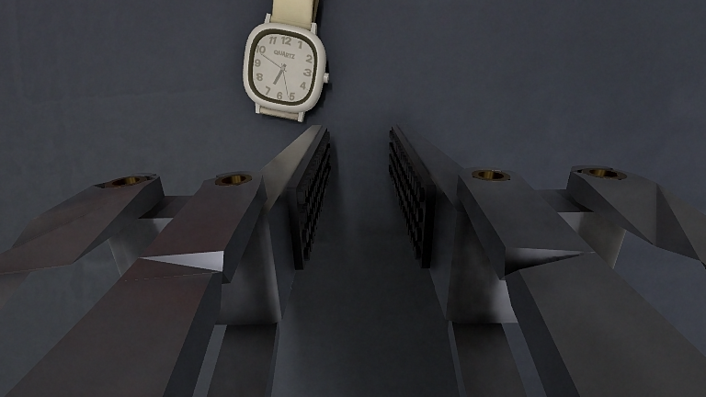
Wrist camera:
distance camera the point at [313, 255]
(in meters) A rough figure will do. About 0.15 m
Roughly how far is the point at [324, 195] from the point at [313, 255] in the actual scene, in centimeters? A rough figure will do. About 5 cm
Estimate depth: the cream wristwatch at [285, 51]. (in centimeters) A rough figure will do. About 13 cm
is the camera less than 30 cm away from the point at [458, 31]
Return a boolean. True
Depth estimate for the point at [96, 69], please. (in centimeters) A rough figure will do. About 15 cm
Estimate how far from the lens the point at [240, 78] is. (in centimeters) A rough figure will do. About 15 cm
